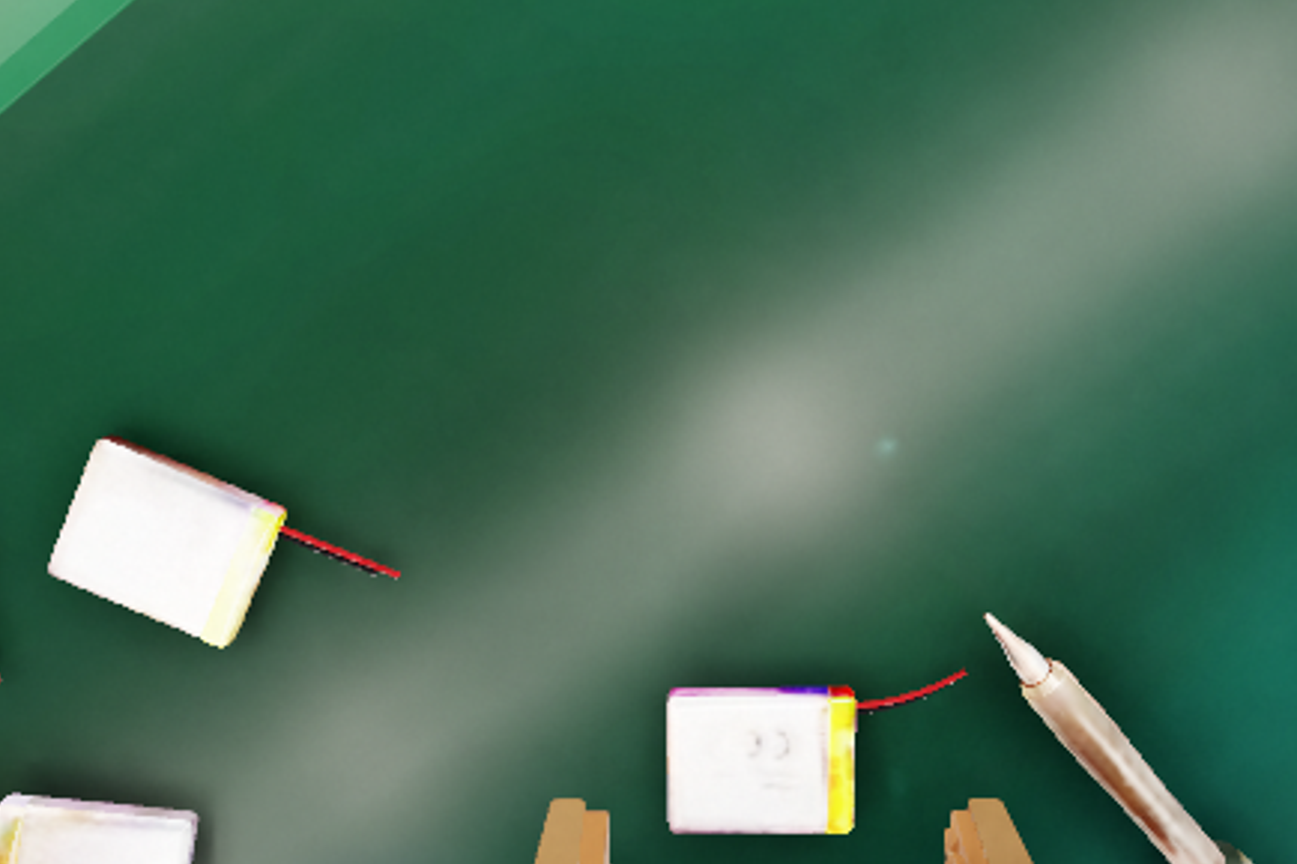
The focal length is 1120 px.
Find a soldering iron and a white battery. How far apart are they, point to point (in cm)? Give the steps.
Soldering iron: at (1149, 799), depth ≈ 15.7 cm
White battery: at (772, 775), depth ≈ 16.3 cm
Difference across the image ≈ 5.2 cm
Depth difference = 16.3 - 15.7 = 0.6 cm
Distance = sqrt(difference across the image^2 + depth difference^2) = sqrt(5.2^2 + 0.6^2) = 5.2 cm
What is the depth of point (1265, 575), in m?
0.16
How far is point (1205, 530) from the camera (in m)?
0.16
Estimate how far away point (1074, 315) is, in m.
0.16
